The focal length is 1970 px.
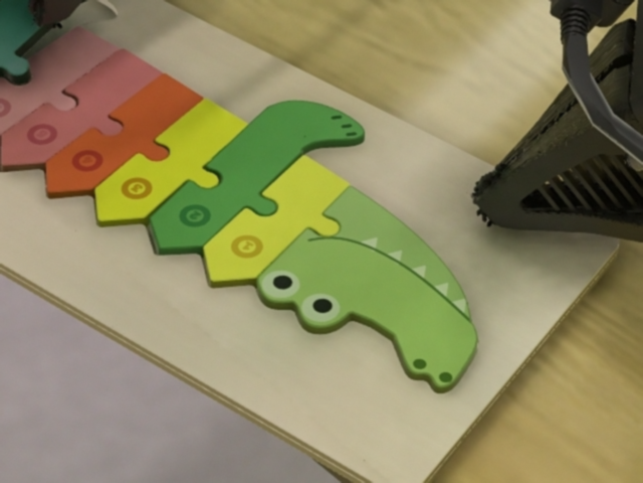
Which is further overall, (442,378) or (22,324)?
(22,324)

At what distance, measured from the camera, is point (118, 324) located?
617mm

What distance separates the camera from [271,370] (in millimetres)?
605

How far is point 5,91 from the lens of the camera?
2.254 feet

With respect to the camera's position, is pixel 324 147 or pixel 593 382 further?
pixel 324 147

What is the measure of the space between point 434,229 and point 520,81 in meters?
0.089

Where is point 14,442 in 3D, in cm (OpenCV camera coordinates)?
(-23.8, 15.5, 152.3)

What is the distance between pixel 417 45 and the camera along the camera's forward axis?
72.3cm

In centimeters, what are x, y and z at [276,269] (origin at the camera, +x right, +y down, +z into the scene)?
(-1.4, 0.9, 63.0)

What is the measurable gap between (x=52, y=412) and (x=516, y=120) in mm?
911

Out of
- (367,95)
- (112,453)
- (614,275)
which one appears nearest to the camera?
(614,275)

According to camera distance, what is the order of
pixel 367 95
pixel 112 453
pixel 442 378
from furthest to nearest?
pixel 112 453
pixel 367 95
pixel 442 378

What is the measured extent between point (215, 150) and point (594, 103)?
183 millimetres

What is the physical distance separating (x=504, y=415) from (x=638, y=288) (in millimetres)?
71

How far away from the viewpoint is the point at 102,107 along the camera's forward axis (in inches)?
26.86

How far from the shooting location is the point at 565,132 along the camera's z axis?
601 millimetres

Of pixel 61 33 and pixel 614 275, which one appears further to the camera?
pixel 61 33

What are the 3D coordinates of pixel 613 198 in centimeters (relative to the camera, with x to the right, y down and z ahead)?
(9.2, -1.4, 62.3)

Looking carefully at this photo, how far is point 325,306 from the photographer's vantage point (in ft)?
2.032

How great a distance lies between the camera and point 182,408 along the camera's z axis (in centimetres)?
155.0

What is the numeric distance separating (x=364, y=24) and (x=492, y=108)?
0.209ft

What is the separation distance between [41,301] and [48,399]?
106mm

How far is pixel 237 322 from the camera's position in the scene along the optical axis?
618mm
